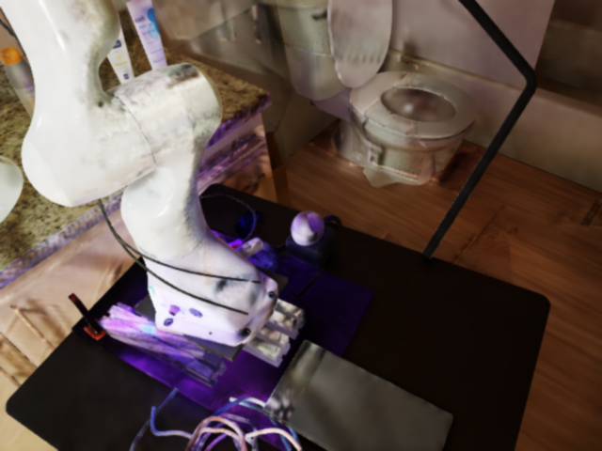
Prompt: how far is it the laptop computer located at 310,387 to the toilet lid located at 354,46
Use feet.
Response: 5.0 feet

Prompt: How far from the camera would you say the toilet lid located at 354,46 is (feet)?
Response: 6.2 feet

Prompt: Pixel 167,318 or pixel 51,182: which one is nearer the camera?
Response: pixel 51,182

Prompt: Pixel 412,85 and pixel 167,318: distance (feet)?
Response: 5.2 feet

